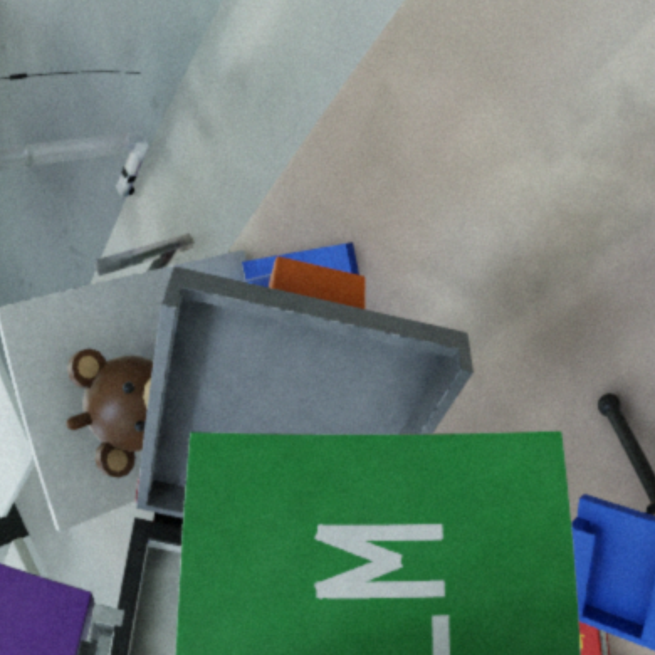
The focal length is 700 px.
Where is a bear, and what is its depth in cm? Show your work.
Position in the image: (110, 405)
Edges: (97, 468), (111, 359)
Span in pixels = sqrt((111 - 97)**2 + (468 - 359)**2) = 110 px
Real span ~ 7.5 cm
Depth = focal length * real span / span in pixels = 700 * 7.5 / 110 = 47.7 cm
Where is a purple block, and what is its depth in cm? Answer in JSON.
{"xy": [39, 632], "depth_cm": 21.3}
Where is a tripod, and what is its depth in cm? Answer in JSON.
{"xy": [610, 561], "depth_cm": 28.4}
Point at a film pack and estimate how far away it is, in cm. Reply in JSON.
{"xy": [326, 560], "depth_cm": 11.4}
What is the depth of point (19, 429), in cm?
134.5
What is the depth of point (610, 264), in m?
0.368
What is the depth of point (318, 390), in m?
0.211
